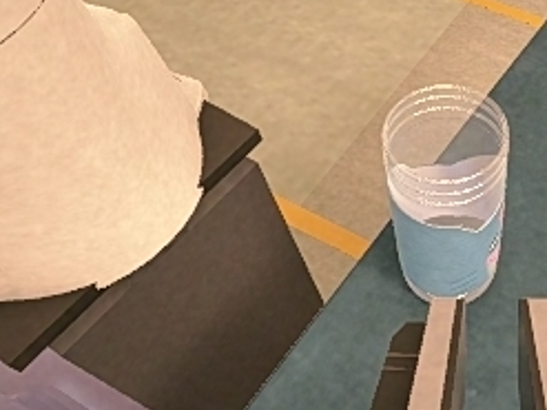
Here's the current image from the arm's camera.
Question: How far is the clear plastic jar at 448,149 from the spot at pixel 244,400? Answer in centimetres. Format: JSON
Answer: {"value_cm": 33.9}

Question: What is the depth value of the clear plastic jar at 448,149? Answer in centimetres. Format: JSON
Answer: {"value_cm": 28.9}

Question: For this image, determine the depth of the spot at pixel 178,300. Answer in centimetres. Format: JSON
Answer: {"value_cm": 41.6}

Question: Hey, which is nearer the camera, the spot at pixel 222,224 or the spot at pixel 463,18? Format: JSON
Answer: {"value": "spot at pixel 222,224"}

